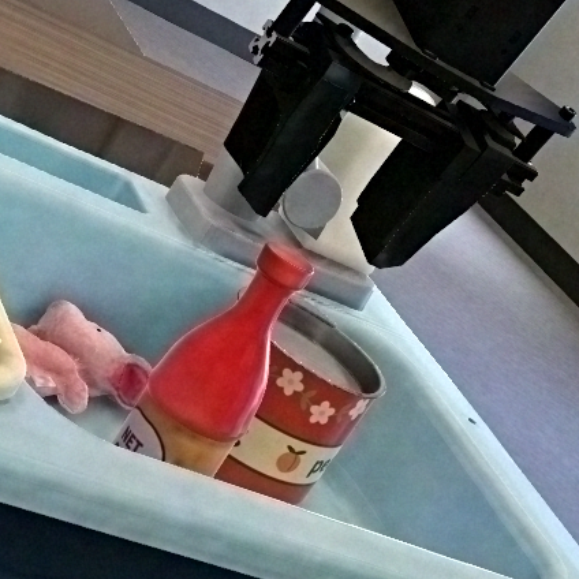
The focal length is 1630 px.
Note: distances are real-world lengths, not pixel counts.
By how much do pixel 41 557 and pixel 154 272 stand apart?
0.20 m

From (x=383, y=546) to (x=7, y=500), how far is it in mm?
124

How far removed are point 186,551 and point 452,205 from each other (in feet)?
0.42

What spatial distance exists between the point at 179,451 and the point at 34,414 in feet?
0.22

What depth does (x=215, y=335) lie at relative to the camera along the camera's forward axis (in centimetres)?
48.4

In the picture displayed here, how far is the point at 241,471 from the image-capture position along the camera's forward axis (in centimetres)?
59.4

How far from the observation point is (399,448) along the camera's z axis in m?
0.64

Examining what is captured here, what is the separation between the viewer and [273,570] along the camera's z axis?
0.45 meters

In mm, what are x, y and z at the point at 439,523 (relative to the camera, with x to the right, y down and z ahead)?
(55, 87, 603)

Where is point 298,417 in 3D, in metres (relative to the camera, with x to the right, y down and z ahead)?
(0.003, 0.046, 0.587)

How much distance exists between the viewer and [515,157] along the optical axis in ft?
1.59

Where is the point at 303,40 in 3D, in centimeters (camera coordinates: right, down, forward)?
(0.4, -6.8, 44.8)

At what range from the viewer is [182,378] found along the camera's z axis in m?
0.48

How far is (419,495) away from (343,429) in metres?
0.04

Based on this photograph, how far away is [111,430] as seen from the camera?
58.4 cm

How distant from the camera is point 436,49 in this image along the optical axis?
0.44 meters

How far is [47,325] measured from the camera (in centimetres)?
59.1

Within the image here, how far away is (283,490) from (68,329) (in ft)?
0.32
